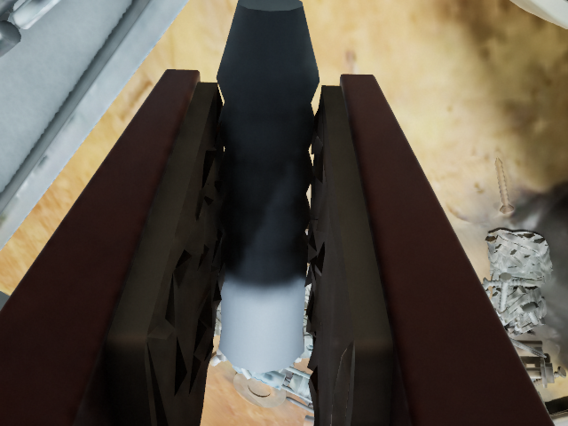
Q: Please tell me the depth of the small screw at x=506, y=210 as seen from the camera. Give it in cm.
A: 28
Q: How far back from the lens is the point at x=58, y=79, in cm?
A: 31
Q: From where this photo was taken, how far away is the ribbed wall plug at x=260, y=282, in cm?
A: 7
